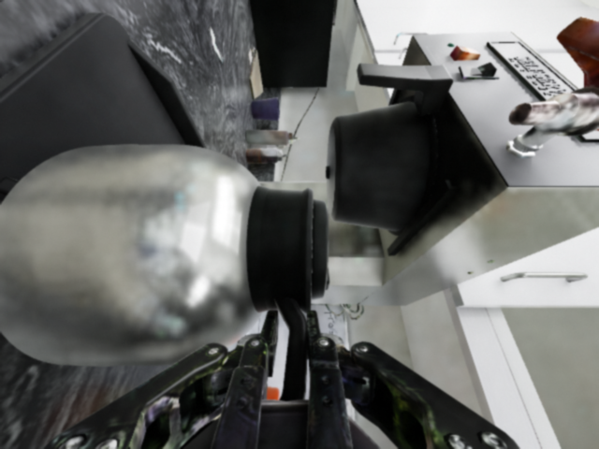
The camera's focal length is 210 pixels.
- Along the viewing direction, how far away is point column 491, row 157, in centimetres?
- 13.9 centimetres
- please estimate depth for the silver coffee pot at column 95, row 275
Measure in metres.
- 0.097 metres
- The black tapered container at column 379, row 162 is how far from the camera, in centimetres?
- 20.3 centimetres
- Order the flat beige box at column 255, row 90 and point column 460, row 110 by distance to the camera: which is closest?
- point column 460, row 110
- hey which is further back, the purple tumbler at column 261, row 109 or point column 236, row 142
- the purple tumbler at column 261, row 109
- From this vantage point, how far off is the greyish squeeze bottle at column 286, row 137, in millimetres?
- 802 millimetres
